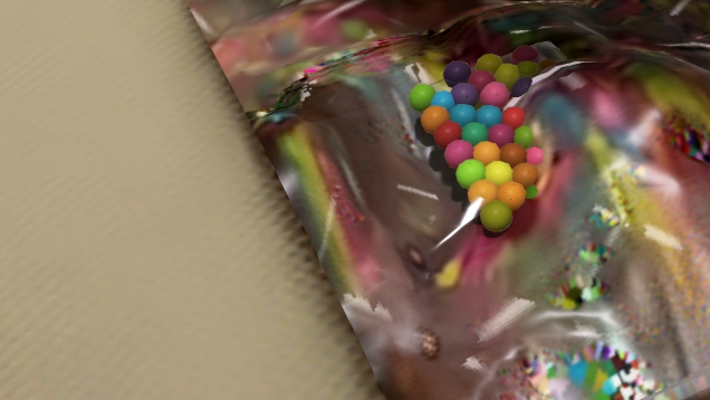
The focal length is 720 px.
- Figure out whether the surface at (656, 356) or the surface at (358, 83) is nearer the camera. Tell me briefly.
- It's the surface at (656, 356).
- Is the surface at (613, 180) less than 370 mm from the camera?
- Yes
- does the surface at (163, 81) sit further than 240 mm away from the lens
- No
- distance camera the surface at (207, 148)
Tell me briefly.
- 89 mm or so.
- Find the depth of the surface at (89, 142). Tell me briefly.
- Depth: 92 mm.
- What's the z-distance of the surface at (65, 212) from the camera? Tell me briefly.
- That's 85 mm.
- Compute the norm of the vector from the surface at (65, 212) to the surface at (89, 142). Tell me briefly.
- roughly 11 mm
